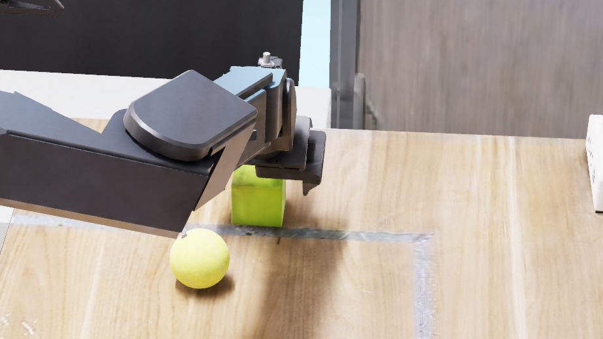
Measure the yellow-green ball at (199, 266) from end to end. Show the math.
Physical size ≈ 6.3 cm
Edges: (199, 228), (199, 288)
Size in pixels = 288 - 228 = 60 px
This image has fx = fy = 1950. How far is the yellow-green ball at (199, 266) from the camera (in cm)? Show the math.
Distance = focal length × physical size / size in pixels = 1950 × 6.3 / 60 = 204.8 cm
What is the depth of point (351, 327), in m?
2.04
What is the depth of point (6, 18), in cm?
368.7
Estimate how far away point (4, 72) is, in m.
3.56
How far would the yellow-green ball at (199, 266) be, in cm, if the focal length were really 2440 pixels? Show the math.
Distance = focal length × physical size / size in pixels = 2440 × 6.3 / 60 = 256.2 cm
